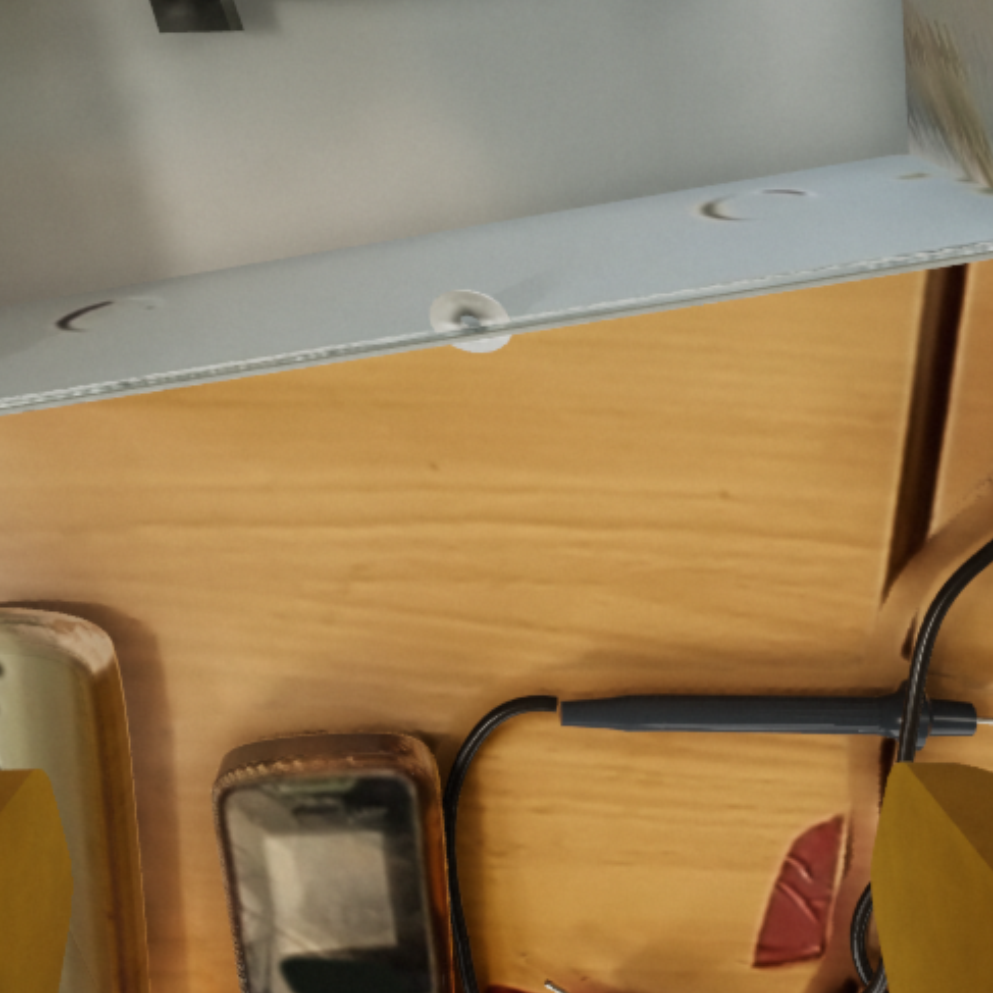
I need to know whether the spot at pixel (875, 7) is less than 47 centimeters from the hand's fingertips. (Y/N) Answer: Y
